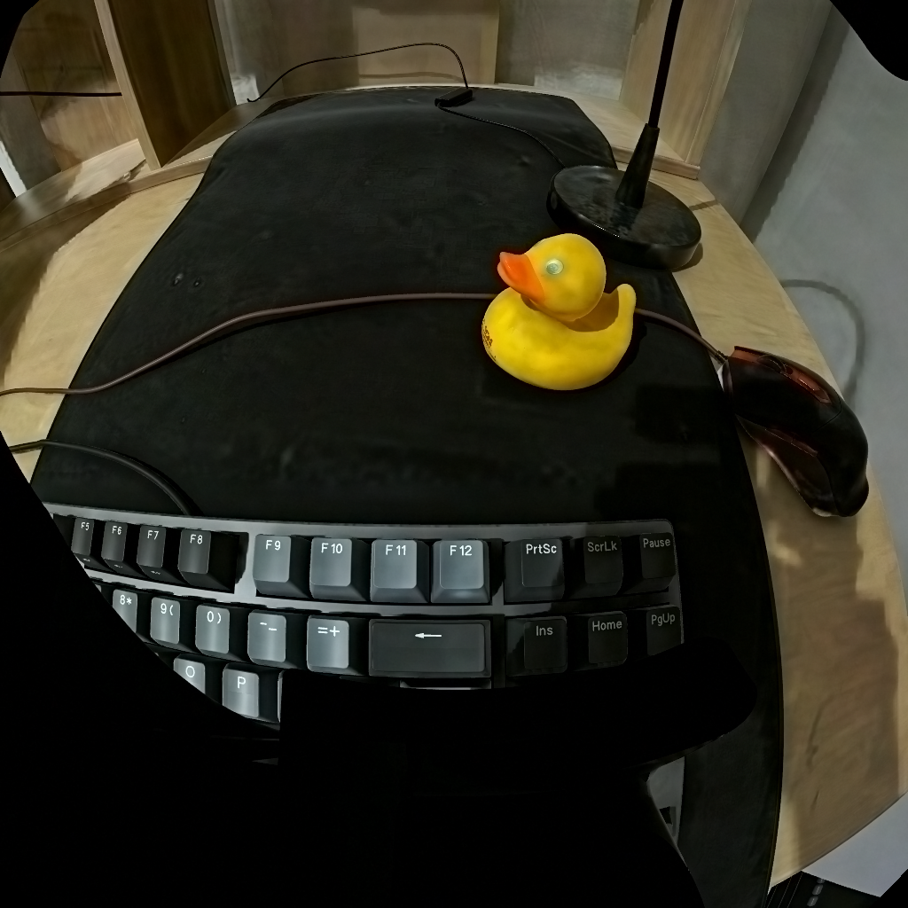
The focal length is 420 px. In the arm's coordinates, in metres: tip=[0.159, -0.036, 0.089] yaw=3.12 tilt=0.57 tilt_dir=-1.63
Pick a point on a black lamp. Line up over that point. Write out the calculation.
Black lamp: at (622, 234)
Spot straight below the gripper: (413, 730)
Error right in the image ~ 0.121 m
Error up in the image ~ 0.252 m
Image right, in the arm's axes = (cos(yaw), sin(yaw)) = (cos(3.12), sin(3.12)) = (-1.000, 0.022)
Image up, in the arm's axes = (-sin(yaw), cos(yaw)) = (-0.022, -1.000)
Move = error right * image right + error up * image up = 0.121 * (-1.000, 0.022) + 0.252 * (-0.022, -1.000) = (-0.127, -0.249) m
Goal = tip + move = (0.159, -0.036) + (-0.127, -0.249) = (0.032, -0.285) m
Distance to move = sqrt((-0.127)**2 + (-0.249)**2) = 0.280 m
Lined up before the move (within 0.02 m)? 0.280 >= 0.02, so no
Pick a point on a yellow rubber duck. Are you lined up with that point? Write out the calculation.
Yellow rubber duck: at (585, 324)
Spot straight below the gripper: (413, 730)
Error right in the image ~ 0.074 m
Error up in the image ~ 0.160 m
Image right, in the arm's axes = (cos(yaw), sin(yaw)) = (cos(3.12), sin(3.12)) = (-1.000, 0.022)
Image up, in the arm's axes = (-sin(yaw), cos(yaw)) = (-0.022, -1.000)
Move = error right * image right + error up * image up = 0.074 * (-1.000, 0.022) + 0.160 * (-0.022, -1.000) = (-0.078, -0.158) m
Goal = tip + move = (0.159, -0.036) + (-0.078, -0.158) = (0.081, -0.194) m
Distance to move = sqrt((-0.078)**2 + (-0.158)**2) = 0.176 m
Lined up (within 0.02 m)? 0.176 >= 0.02, so no
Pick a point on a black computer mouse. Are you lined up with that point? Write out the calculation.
Black computer mouse: at (820, 462)
Spot straight below the gripper: (413, 730)
Error right in the image ~ 0.196 m
Error up in the image ~ 0.090 m
Image right, in the arm's axes = (cos(yaw), sin(yaw)) = (cos(3.12), sin(3.12)) = (-1.000, 0.022)
Image up, in the arm's axes = (-sin(yaw), cos(yaw)) = (-0.022, -1.000)
Move = error right * image right + error up * image up = 0.196 * (-1.000, 0.022) + 0.090 * (-0.022, -1.000) = (-0.198, -0.086) m
Goal = tip + move = (0.159, -0.036) + (-0.198, -0.086) = (-0.039, -0.122) m
Distance to move = sqrt((-0.198)**2 + (-0.086)**2) = 0.216 m
Lined up (within 0.02 m)? 0.216 >= 0.02, so no
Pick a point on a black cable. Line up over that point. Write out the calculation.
Black cable: at (163, 481)
Spot straight below the gripper: (413, 730)
Error right in the image ~ -0.120 m
Error up in the image ~ 0.085 m
Image right, in the arm's axes = (cos(yaw), sin(yaw)) = (cos(3.12), sin(3.12)) = (-1.000, 0.022)
Image up, in the arm's axes = (-sin(yaw), cos(yaw)) = (-0.022, -1.000)
Move = error right * image right + error up * image up = -0.120 * (-1.000, 0.022) + 0.085 * (-0.022, -1.000) = (0.118, -0.088) m
Goal = tip + move = (0.159, -0.036) + (0.118, -0.088) = (0.277, -0.124) m
Distance to move = sqrt(0.118**2 + (-0.088)**2) = 0.147 m
Lined up before the move (within 0.02 m)? 0.147 >= 0.02, so no
